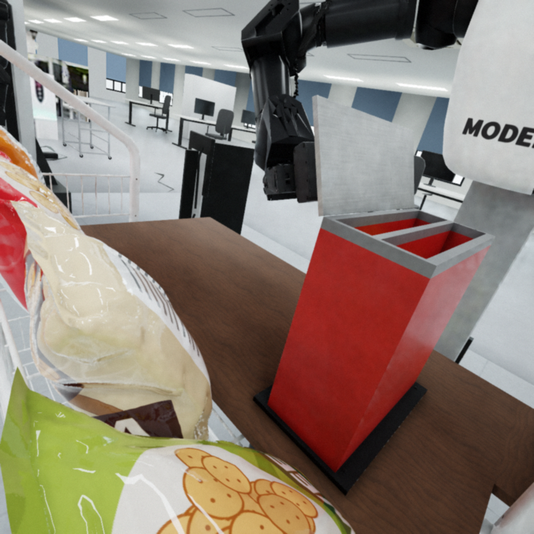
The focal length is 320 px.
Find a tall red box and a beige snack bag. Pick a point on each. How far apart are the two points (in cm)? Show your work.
Tall red box: pixel (404, 294), depth ≈ 18.2 cm
Beige snack bag: pixel (81, 284), depth ≈ 14.2 cm
Gap across the image ≈ 16.3 cm
Depth gap = 18.2 − 14.2 = 4.0 cm
Distance = √(gap across the image² + depth gap²) = √(16.3² + 4.0²) = 16.8 cm
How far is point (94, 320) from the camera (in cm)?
12.5
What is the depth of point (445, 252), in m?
0.196
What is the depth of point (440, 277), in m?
0.190
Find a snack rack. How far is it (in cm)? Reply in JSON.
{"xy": [107, 125], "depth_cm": 53.7}
